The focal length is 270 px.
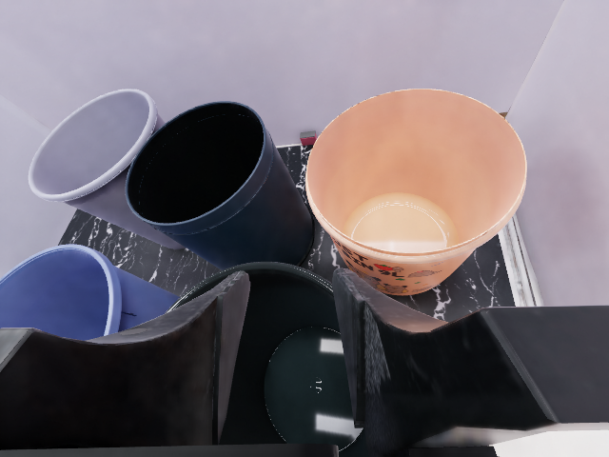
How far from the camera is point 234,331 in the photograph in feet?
0.392

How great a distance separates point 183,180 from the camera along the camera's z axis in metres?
0.507

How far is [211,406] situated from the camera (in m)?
0.099

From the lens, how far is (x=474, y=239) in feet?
0.828

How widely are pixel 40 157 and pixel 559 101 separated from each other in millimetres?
857

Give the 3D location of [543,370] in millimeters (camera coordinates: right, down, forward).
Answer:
(26, 15, 29)

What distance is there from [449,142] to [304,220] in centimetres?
26.8

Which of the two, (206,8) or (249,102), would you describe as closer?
(206,8)

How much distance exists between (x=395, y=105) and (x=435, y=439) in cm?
40.2

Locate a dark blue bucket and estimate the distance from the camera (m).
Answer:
(223, 171), 0.562 m

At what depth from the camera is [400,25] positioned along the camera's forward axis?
45.7cm

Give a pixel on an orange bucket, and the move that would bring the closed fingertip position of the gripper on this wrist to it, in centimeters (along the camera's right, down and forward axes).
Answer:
(413, 194), offset (22.4, -8.6, 39.7)

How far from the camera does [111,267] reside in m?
0.333

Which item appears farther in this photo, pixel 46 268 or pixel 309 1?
pixel 309 1

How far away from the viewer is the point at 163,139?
446mm

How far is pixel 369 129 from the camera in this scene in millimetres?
411

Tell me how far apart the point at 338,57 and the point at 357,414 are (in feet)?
1.880

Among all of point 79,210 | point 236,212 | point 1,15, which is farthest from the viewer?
point 79,210

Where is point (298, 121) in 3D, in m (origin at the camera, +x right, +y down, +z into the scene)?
(-0.015, -0.262, 0.660)
